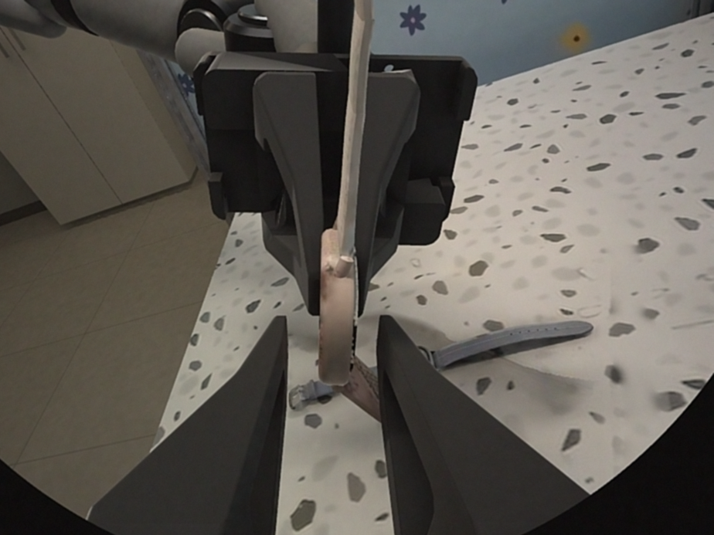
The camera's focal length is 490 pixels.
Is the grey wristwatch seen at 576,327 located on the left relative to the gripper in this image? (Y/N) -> N.
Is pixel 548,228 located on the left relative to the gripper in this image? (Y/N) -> N.
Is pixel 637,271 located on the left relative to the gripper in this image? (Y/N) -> N.
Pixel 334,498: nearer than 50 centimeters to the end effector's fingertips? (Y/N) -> Y.
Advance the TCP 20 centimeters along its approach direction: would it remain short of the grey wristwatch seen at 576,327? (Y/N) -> N.
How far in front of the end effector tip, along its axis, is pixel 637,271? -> Roughly 192 millimeters.
